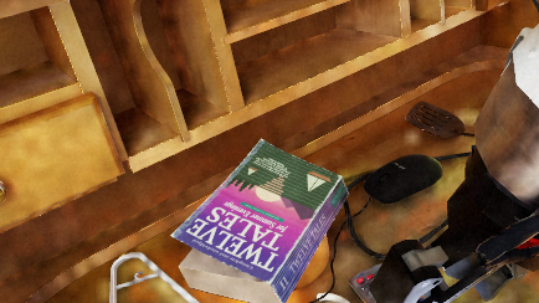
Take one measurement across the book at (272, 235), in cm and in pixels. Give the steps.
Real size ≈ 11.7 cm
Edges: (208, 198), (311, 258)
Size in pixels = √((311 - 208)² + (258 - 198)²) = 119 px
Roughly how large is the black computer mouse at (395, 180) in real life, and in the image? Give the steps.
Real size ≈ 10.1 cm
Edges: (369, 194), (437, 160)
Size in pixels = √((437 - 369)² + (194 - 160)²) = 76 px
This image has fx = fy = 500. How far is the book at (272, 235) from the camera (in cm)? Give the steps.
Distance from the camera = focal length · real size / size in pixels = 500 · 11.7 / 119 = 49.2 cm
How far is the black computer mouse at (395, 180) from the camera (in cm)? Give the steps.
Distance from the camera = focal length · real size / size in pixels = 500 · 10.1 / 76 = 66.4 cm
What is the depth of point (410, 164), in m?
0.633
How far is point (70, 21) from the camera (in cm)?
43.2
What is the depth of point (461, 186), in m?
0.292
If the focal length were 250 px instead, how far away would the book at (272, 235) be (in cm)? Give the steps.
Distance from the camera = focal length · real size / size in pixels = 250 · 11.7 / 119 = 24.6 cm
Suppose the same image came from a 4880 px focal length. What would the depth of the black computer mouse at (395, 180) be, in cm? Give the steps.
Distance from the camera = focal length · real size / size in pixels = 4880 · 10.1 / 76 = 648.5 cm
